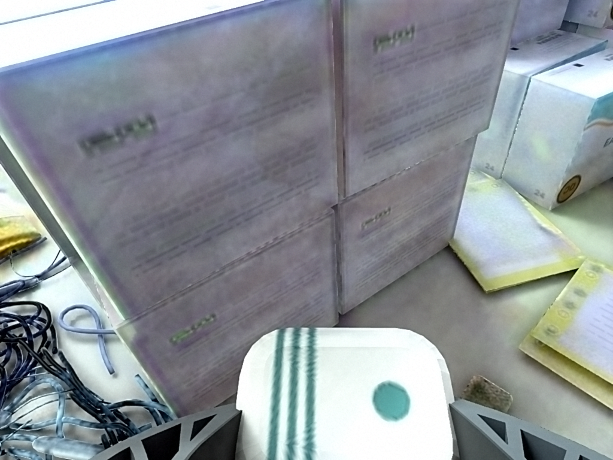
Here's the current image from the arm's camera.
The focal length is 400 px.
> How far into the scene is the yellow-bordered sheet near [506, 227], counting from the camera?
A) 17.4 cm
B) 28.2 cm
B) 28.2 cm
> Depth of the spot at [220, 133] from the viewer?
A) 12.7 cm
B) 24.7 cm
A) 12.7 cm
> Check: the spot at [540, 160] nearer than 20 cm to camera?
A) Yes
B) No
B) No
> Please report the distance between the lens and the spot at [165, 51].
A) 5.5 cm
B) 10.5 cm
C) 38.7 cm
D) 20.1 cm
B) 10.5 cm
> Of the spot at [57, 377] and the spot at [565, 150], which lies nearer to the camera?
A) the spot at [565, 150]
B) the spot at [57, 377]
B) the spot at [57, 377]
